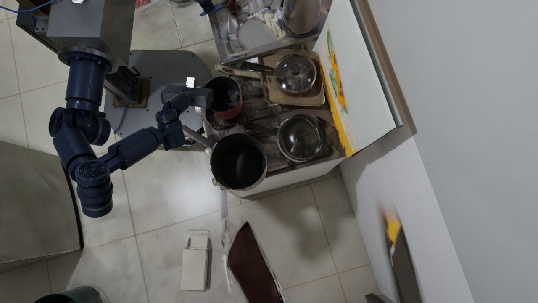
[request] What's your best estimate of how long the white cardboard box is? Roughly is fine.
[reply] 0.3m
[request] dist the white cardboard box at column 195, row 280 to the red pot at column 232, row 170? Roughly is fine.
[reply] 1.0m
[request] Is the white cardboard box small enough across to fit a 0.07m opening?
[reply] no
